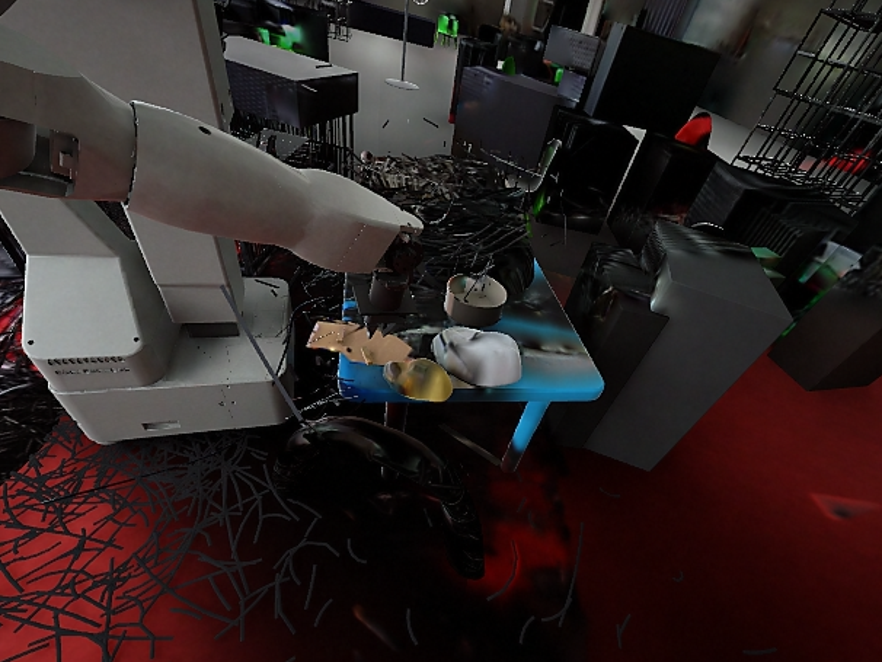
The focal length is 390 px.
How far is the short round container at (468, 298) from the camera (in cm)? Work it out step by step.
Real span ≈ 14.2 cm
Opposite edges: (446, 294), (503, 306)
Span in the image = √((503 − 446)² + (306 − 294)²) = 58 px
Distance from the camera = focal length × real span ÷ span in the image = 390 × 14.2 ÷ 58 = 95.5 cm
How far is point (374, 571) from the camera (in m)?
0.991
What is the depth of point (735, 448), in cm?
157.7
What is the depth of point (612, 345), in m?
1.075
